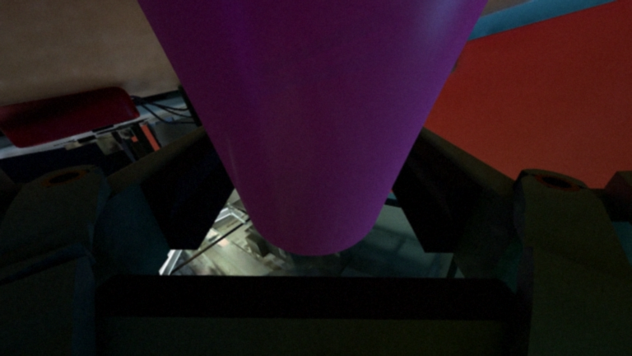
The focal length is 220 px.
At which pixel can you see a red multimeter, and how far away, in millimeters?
(90, 106), 310 millimeters

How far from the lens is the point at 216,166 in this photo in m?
0.079

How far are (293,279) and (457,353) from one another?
0.018 meters

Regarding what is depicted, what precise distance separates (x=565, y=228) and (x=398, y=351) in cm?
3.1

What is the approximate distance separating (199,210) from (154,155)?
19mm

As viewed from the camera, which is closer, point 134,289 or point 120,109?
point 134,289

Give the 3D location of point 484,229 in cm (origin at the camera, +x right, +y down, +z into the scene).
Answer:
(3.7, 1.1, 4.8)

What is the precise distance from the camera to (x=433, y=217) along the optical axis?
0.060 meters

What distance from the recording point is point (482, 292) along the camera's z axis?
0.086 feet

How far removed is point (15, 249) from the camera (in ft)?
0.092

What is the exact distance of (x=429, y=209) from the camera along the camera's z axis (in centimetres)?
6.3

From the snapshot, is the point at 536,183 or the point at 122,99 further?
the point at 122,99

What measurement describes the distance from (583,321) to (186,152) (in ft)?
0.260

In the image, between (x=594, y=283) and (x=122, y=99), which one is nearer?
(x=594, y=283)

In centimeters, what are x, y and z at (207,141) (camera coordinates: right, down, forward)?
(-3.6, -1.2, 7.2)

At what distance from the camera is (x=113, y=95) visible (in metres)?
0.324

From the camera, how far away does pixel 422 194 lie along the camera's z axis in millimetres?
68

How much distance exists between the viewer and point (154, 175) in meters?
0.052
